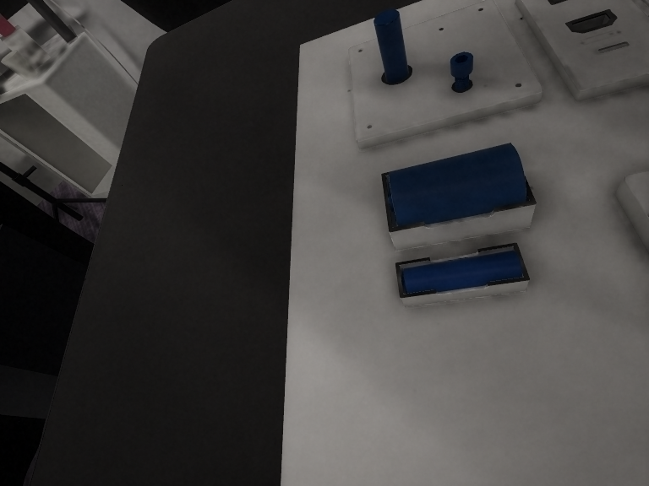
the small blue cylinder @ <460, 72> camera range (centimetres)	21
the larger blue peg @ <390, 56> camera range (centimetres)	23
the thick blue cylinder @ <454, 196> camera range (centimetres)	16
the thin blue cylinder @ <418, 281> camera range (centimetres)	16
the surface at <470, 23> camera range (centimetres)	25
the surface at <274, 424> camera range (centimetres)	17
